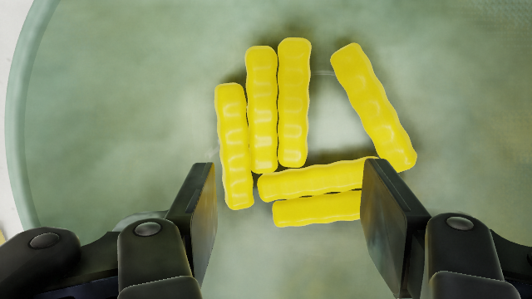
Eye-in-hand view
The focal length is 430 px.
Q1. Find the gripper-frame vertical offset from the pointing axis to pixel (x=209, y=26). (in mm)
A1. 45 mm up

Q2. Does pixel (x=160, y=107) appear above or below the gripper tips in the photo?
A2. above

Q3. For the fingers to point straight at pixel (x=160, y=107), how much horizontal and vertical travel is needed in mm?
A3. 48 mm to the left, 15 mm up

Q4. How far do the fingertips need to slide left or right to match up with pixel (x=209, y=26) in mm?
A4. 27 mm to the left

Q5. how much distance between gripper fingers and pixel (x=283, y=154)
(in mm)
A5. approx. 43 mm

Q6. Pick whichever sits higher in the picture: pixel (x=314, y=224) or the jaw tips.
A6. the jaw tips

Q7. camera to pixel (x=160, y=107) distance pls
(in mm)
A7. approx. 166 mm

